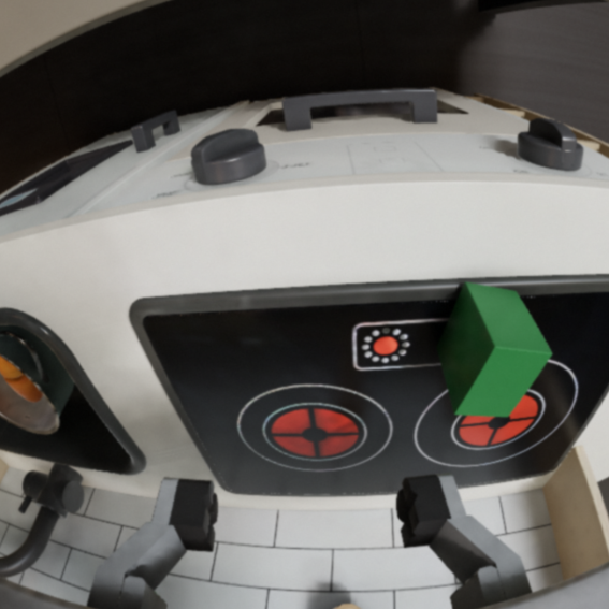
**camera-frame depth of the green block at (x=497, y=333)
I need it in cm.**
11.8 centimetres

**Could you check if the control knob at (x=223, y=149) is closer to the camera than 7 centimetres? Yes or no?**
no

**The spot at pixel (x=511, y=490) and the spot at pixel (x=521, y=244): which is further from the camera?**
the spot at pixel (x=511, y=490)

